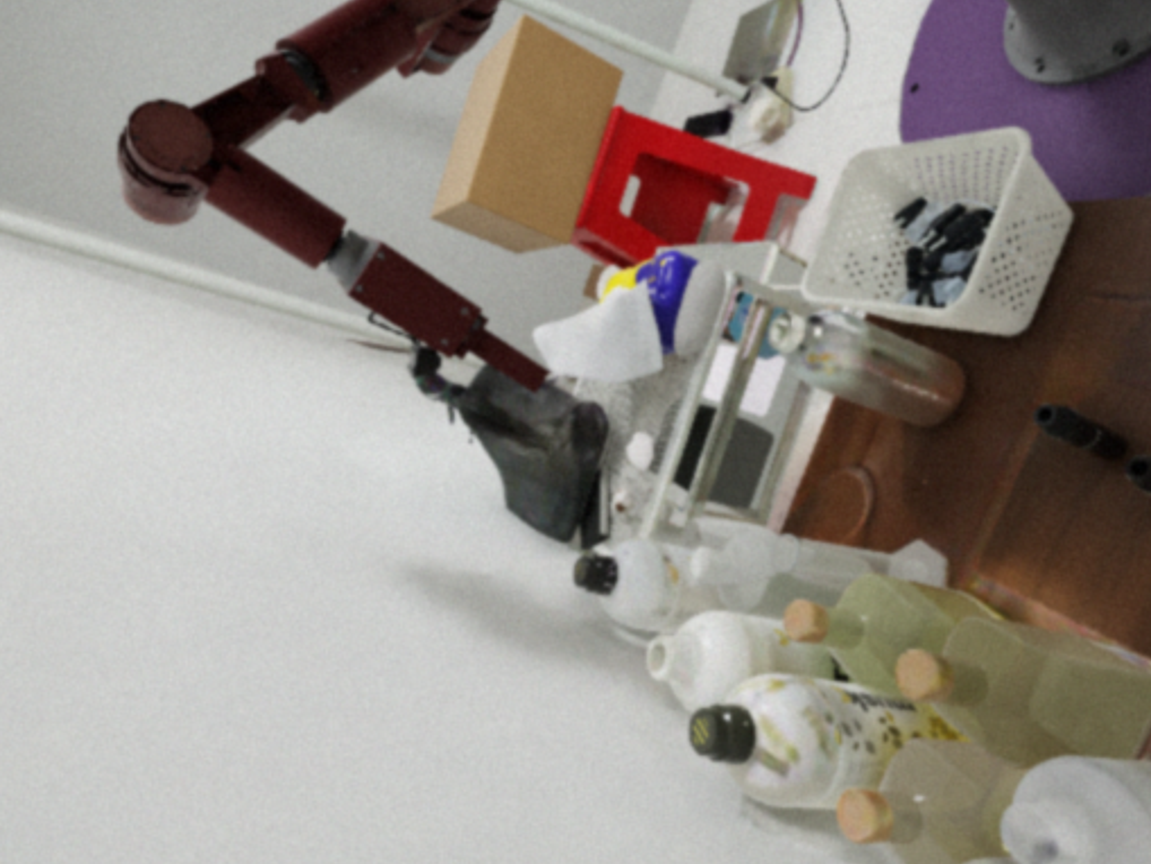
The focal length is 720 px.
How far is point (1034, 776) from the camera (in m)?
0.39
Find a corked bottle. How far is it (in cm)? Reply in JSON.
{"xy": [1014, 684], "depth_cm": 41.7}
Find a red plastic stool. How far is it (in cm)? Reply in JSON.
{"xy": [686, 170], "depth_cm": 179.6}
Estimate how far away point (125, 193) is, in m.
0.54
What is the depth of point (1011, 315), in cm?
59.4
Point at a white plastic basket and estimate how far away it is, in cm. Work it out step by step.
Position in the image: (873, 173)
Endpoints: (832, 197), (1062, 246)
Size in the image = sqrt((1062 - 832)^2 + (246 - 197)^2) = 235 px
Real size ≈ 20.8 cm
Distance = focal length * real size / size in the image = 720 * 20.8 / 235 = 63.7 cm
